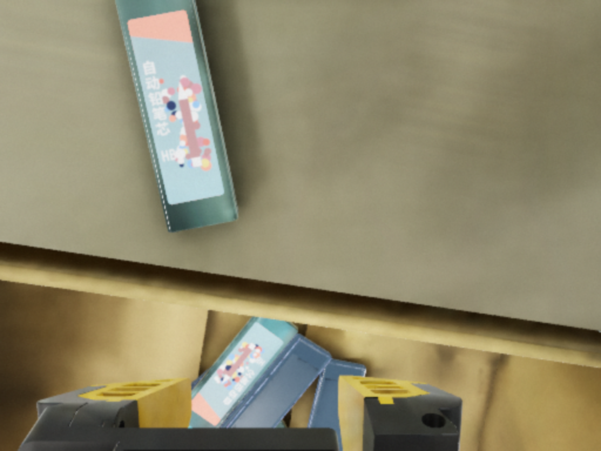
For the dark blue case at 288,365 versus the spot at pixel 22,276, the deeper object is the dark blue case at 288,365.
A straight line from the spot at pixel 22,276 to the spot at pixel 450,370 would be 0.29 m long.
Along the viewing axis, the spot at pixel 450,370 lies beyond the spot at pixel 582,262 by 0.14 m.
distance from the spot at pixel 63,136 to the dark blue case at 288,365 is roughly 0.21 m
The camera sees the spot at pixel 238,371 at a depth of 0.40 m.
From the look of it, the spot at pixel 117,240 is 0.27 m from the camera.
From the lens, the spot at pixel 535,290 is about 0.28 m away.
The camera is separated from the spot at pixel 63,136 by 0.26 m.
